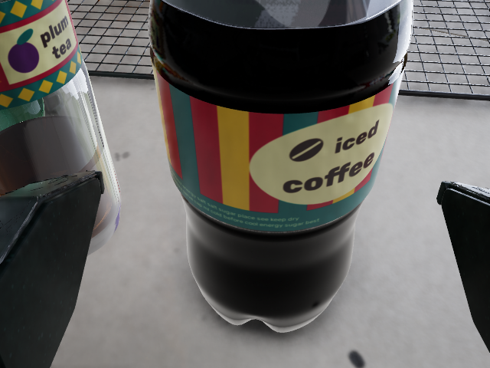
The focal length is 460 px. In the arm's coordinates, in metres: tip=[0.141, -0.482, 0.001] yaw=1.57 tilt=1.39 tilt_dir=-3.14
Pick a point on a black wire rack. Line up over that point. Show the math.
Black wire rack: at (481, 96)
Spot straight below the gripper: (264, 354)
Offset right in the picture ≈ 0.134 m
Offset up in the picture ≈ 0.158 m
Picture right, in the arm's axes = (cos(yaw), sin(yaw)) = (cos(1.57), sin(1.57)) = (0.001, 1.000)
Picture up, in the arm's axes = (-sin(yaw), cos(yaw)) = (-1.000, 0.001)
Move = offset right × picture right + offset up × picture up = 0.134 × (0.001, 1.000) + 0.158 × (-1.000, 0.001) = (-0.158, 0.134) m
Target = tip + move = (0.141, -0.482) + (-0.158, 0.134) = (-0.017, -0.348) m
Length of the move = √((-0.158)² + 0.134²) = 0.207 m
Lined up to begin with (within 0.02 m)? 0.207 ≥ 0.02, so no
